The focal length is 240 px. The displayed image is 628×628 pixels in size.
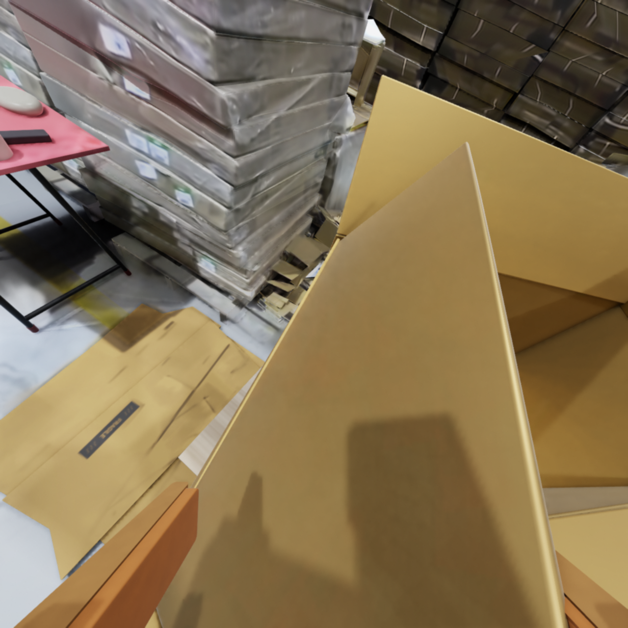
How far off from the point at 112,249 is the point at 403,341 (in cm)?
193.1

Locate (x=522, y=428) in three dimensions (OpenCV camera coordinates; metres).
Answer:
(0.043, 0.024, 0.048)

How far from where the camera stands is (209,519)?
9.6cm

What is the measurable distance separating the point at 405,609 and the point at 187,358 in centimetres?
134.3

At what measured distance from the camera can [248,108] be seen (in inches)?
29.62

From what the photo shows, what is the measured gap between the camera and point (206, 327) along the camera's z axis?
1317 millimetres

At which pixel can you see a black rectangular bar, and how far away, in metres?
(31, 136), 0.716 metres

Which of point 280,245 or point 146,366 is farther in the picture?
point 280,245

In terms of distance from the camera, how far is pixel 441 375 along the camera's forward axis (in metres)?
0.07

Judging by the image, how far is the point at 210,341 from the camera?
128.1 cm

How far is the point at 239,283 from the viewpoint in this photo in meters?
1.30

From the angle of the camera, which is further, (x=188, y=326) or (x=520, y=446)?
(x=188, y=326)

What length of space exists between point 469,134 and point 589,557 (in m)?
0.34

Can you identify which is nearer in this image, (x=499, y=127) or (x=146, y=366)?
(x=499, y=127)

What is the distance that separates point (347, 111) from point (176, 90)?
98.4 cm

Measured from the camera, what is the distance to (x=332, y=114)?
4.092 ft

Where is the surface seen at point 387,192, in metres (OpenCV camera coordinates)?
(0.081, -0.134, 0.260)

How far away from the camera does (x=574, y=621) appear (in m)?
0.03
